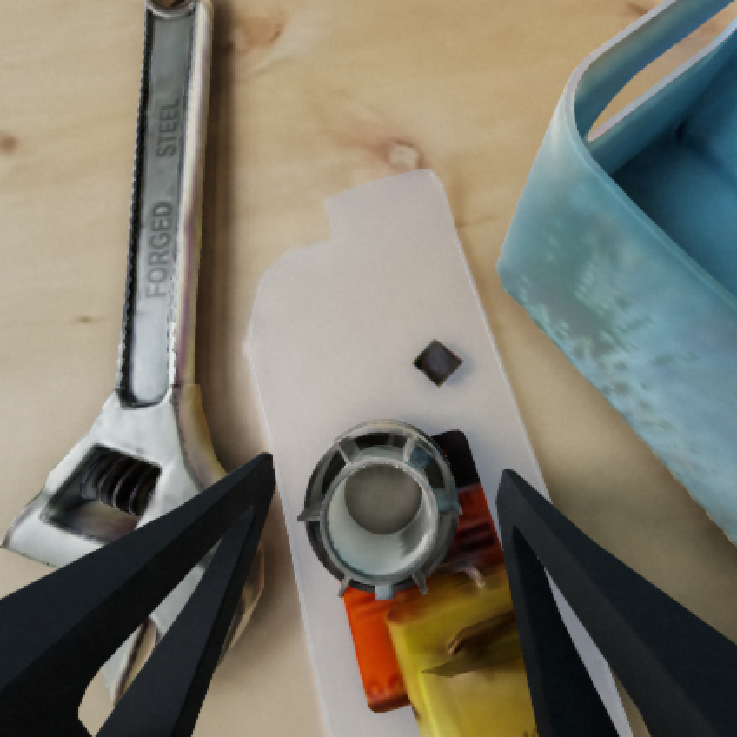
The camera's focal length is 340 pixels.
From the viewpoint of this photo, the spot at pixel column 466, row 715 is 102mm away.
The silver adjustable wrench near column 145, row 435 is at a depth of 123mm.
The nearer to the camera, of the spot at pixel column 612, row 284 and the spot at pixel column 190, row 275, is the spot at pixel column 612, row 284.
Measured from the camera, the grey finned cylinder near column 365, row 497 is 124mm away.
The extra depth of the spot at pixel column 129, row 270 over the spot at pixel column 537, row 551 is 54mm.
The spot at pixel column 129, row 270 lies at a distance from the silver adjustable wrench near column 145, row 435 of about 62mm.
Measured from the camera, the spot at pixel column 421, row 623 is 113mm away.
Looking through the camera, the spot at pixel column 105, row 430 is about 124mm away.
